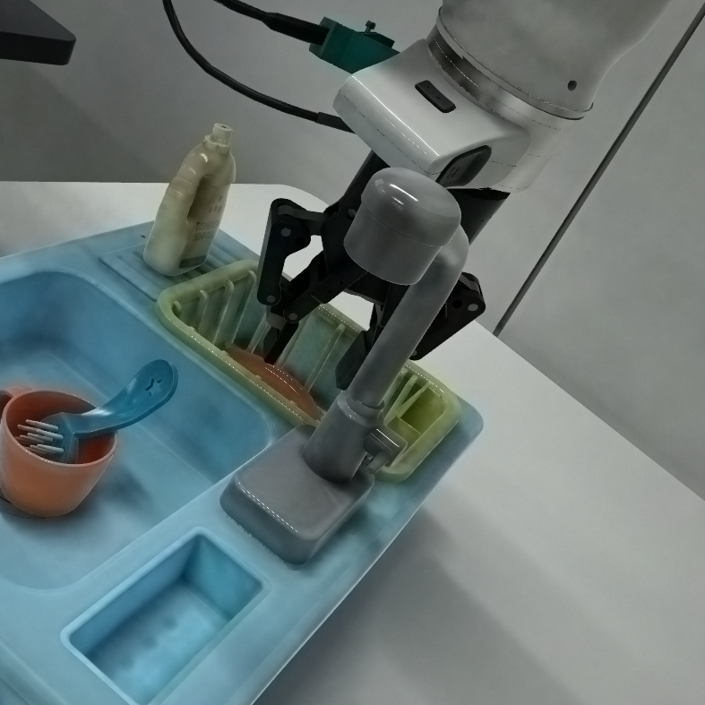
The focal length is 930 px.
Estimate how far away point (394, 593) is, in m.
0.59
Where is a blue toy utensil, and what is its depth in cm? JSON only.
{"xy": [138, 403], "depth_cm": 47.9}
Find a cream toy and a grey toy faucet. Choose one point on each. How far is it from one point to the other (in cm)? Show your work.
Cream toy: at (207, 170), depth ≈ 56.3 cm
Grey toy faucet: at (424, 255), depth ≈ 29.4 cm
Offset across the image ≈ 10.7 cm
Depth offset = 56.3 − 29.4 = 26.9 cm
Straight-line distance = √(offset across the image² + depth offset²) = √(10.7² + 26.9²) = 28.9 cm
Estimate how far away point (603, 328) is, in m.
0.94
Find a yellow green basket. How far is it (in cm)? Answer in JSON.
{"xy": [289, 414], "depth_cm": 51.3}
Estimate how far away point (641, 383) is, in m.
0.92
